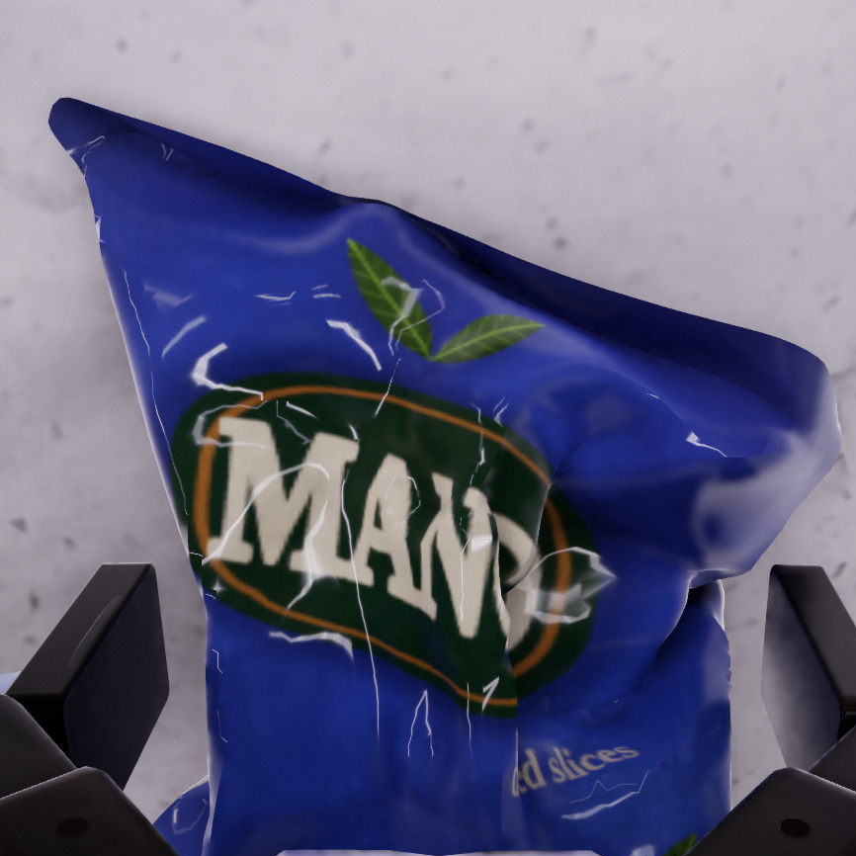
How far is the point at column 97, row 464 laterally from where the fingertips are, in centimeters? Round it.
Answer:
left by 6 cm
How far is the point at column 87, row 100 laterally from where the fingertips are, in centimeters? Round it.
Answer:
left by 6 cm
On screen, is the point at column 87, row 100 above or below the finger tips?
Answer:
above
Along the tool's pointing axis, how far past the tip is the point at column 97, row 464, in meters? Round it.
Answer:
0.03 m
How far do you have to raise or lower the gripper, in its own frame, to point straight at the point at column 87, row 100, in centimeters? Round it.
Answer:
up by 7 cm
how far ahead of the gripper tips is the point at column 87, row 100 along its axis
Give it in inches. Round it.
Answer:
1 in
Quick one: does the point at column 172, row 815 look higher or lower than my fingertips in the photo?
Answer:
lower
